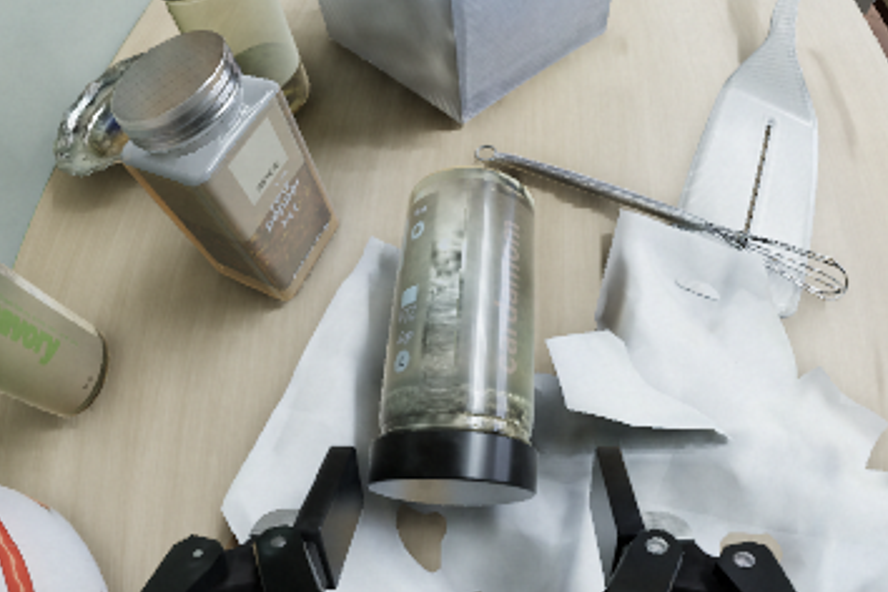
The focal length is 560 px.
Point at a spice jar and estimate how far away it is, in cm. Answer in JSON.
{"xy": [430, 367], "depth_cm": 15.3}
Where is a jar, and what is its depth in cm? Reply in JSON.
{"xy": [41, 352], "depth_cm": 16.2}
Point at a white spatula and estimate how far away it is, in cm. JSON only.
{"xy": [718, 176], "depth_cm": 23.1}
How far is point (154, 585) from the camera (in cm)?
9.6
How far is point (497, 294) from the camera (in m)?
0.16
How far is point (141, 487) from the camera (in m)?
0.19
